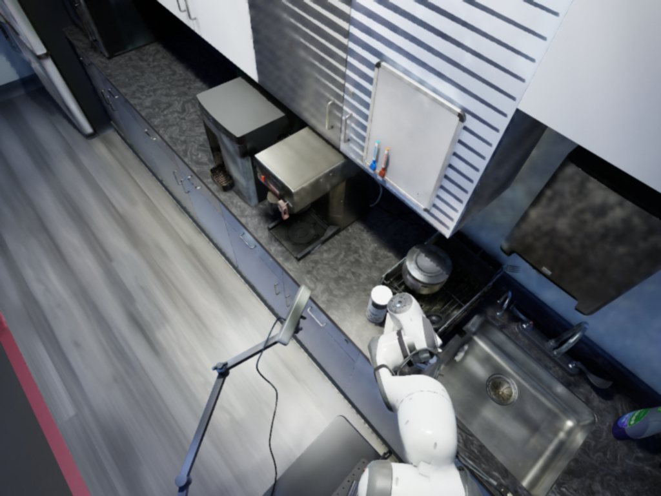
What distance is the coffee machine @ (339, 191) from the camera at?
4.9 ft
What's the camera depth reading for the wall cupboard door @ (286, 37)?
4.0 ft
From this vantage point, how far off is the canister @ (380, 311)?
4.6 ft
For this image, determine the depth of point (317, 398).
7.1 ft
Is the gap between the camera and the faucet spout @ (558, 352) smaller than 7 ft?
Yes
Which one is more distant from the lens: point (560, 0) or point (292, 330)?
Point (292, 330)
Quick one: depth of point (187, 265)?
8.5 ft
